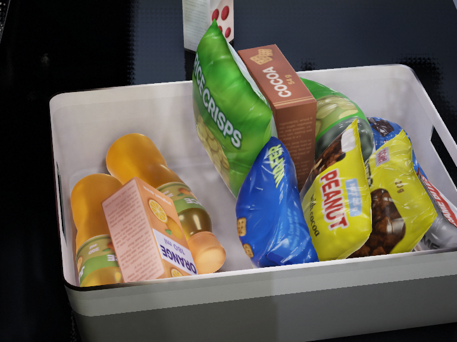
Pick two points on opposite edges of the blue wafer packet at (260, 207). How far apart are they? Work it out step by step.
Real span ≈ 5.1 cm
Edges: (236, 214), (299, 197)
Apparent span = √((299 − 236)² + (214 − 197)²) = 65 px
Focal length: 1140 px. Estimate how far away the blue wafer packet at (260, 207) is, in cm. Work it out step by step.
Depth = focal length × real span / apparent span = 1140 × 5.1 / 65 = 89.4 cm
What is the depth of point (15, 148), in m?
1.09
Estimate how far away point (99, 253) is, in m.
0.88
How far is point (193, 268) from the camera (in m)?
0.88
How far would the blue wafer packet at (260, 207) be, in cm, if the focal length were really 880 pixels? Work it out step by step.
Depth = focal length × real span / apparent span = 880 × 5.1 / 65 = 69.0 cm
